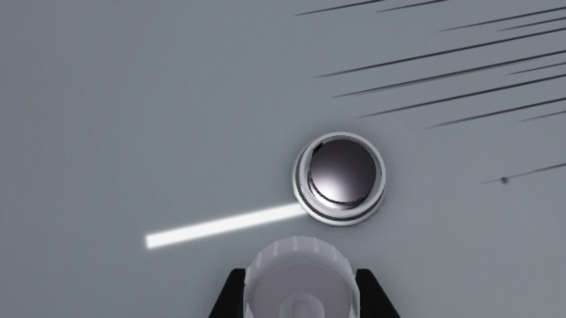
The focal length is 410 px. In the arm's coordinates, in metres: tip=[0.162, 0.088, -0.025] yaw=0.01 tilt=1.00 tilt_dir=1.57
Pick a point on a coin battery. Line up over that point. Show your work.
Coin battery: pixel (350, 180)
Going straight down, the gripper lands at: (298, 281)
Offset right in the picture ≈ 0.016 m
Offset up in the picture ≈ 0.028 m
Picture right, in the arm's axes = (cos(yaw), sin(yaw)) = (cos(0.01), sin(0.01)) = (1.000, 0.010)
Picture up, in the arm's axes = (-sin(yaw), cos(yaw)) = (-0.010, 1.000)
Move = offset right · picture right + offset up · picture up = 0.016 · (1.000, 0.010) + 0.028 · (-0.010, 1.000) = (0.016, 0.028) m
Goal = tip + move = (0.162, 0.088) + (0.016, 0.028) = (0.178, 0.116) m
Length of the move = √(0.016² + 0.028²) = 0.032 m
Lined up before the move (within 0.02 m)? 0.032 ≥ 0.02, so no
